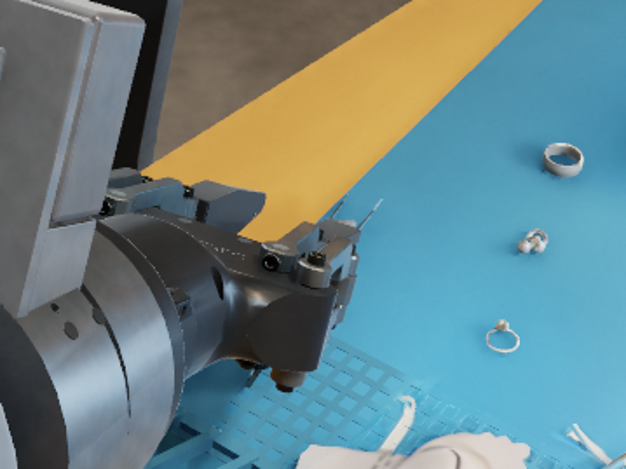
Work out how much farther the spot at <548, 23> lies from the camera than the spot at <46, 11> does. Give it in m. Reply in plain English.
The distance from the camera to the spot at <548, 23> minus the distance to the spot at <46, 11> comes out to 0.46 meters.
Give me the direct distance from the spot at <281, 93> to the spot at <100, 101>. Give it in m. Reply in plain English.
The estimated distance from the spot at <100, 101> to the spot at <281, 93> is 0.39 meters.
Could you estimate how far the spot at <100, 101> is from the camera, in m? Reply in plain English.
The picture puts the spot at <100, 101> at a depth of 0.28 meters.
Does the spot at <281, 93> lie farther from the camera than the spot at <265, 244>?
yep
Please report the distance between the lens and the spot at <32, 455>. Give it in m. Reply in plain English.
The spot at <32, 455> appears at a camera distance of 0.28 meters.
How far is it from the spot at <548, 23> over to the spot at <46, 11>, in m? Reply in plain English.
The spot at <548, 23> and the spot at <46, 11> are 0.49 meters apart.
